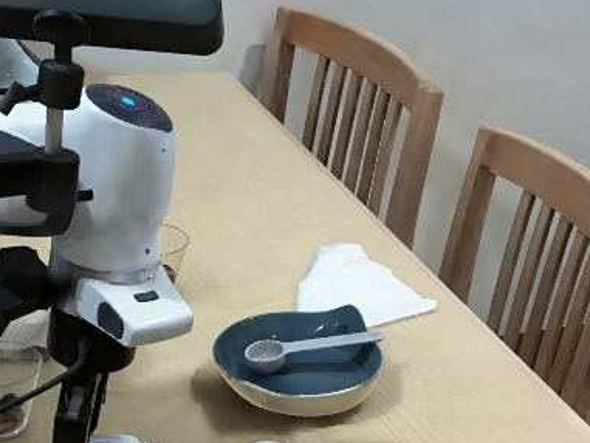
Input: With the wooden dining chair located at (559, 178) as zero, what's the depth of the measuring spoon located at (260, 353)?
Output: around -0.32 m
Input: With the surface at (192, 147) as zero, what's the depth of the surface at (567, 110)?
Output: around 0.74 m
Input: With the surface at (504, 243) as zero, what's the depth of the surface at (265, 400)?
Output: around -1.53 m
